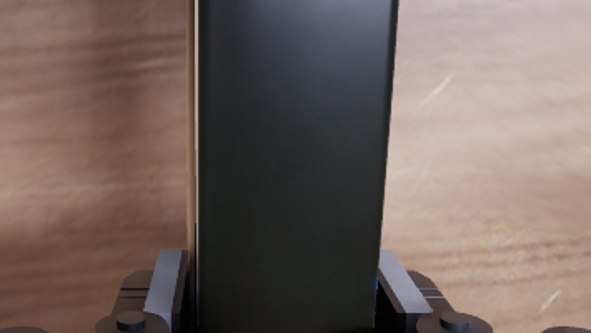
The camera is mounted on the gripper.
(1) Which one is closer to the lens, point (275, 217) or point (114, 70), in this image?
[A] point (275, 217)
[B] point (114, 70)
Solution: A
(2) Of point (267, 114) and point (140, 34), is the latter farther from the camera?
[A] Yes
[B] No
Solution: A
(3) how far is it point (140, 34) to point (275, 217)
[A] 13.5 cm
[B] 25.8 cm
Solution: A
(4) Given point (59, 217) and point (247, 80), return the one closer to the camera.
[A] point (247, 80)
[B] point (59, 217)
Solution: A
(5) Estimate the distance that separates point (267, 114) and point (433, 247).
[A] 8.1 cm
[B] 11.6 cm
[C] 16.6 cm
[D] 5.6 cm
Solution: C
(6) Tell me how far into the scene point (433, 247) sits, measured from the camera.
[A] 26.2 cm
[B] 39.7 cm
Solution: A
(7) how far between point (114, 70) and point (247, 80)
[A] 44.8 cm
[B] 13.6 cm
[C] 24.7 cm
Solution: B
